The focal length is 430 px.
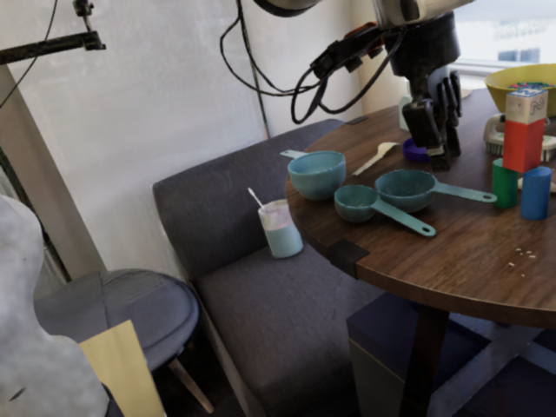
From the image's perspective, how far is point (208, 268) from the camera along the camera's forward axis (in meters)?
1.750

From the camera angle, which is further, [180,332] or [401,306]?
[180,332]

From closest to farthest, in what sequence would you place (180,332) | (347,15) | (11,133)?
1. (180,332)
2. (11,133)
3. (347,15)

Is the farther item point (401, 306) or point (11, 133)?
point (11, 133)

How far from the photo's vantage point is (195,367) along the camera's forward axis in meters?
1.878

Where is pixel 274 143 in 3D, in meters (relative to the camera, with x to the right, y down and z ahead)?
(-0.017, -0.288, 1.905)

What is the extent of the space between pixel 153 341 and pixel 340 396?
0.636 metres

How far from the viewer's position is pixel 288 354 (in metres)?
1.280

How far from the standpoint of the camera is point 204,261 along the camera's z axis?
1.731m

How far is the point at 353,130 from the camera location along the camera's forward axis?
93.7 centimetres

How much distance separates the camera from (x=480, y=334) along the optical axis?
917 mm

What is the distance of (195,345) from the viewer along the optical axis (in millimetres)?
2004

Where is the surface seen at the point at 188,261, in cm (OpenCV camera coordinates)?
(-35.7, 20.9, 170.0)

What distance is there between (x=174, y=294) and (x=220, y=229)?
309 mm

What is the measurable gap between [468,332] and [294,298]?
674 millimetres

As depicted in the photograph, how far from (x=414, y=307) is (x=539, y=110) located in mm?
656

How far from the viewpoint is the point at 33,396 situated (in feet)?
1.254
